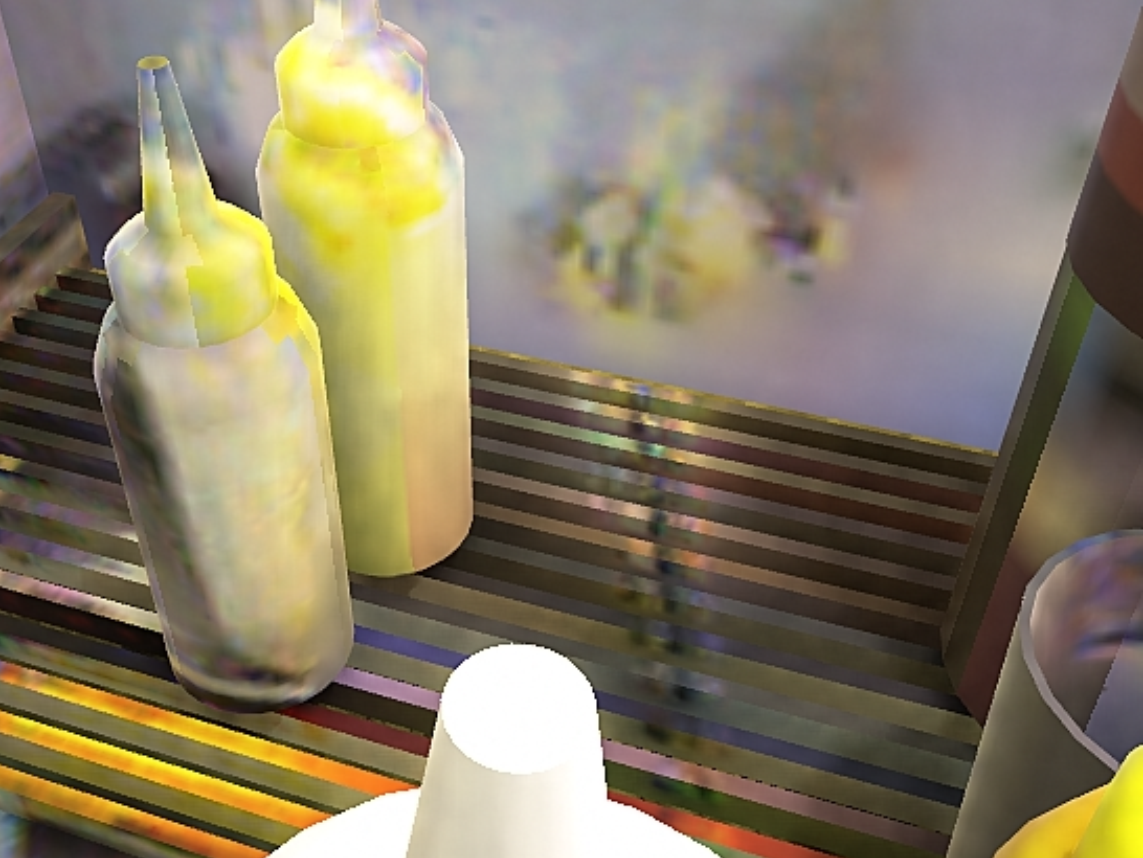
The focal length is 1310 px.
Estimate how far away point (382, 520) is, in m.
0.372
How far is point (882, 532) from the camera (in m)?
0.405
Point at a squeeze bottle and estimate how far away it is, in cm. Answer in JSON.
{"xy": [229, 427], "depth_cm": 28.5}
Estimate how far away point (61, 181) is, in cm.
70.3
